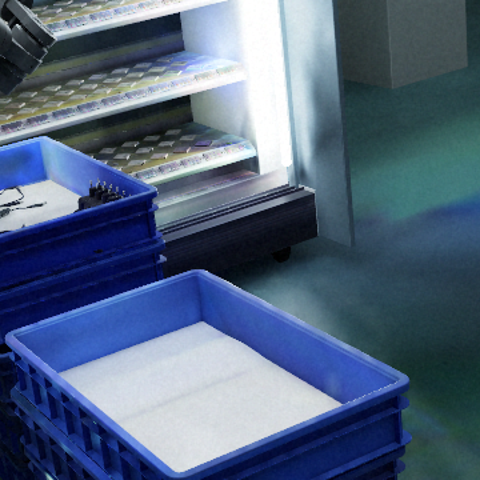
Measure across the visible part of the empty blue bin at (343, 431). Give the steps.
True span: about 67.4 cm
Edges: (17, 374), (404, 374)
Span in the image = 404 - 17 = 387 px
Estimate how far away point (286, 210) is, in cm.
334.7
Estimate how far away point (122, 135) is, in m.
3.588
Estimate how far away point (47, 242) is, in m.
2.338
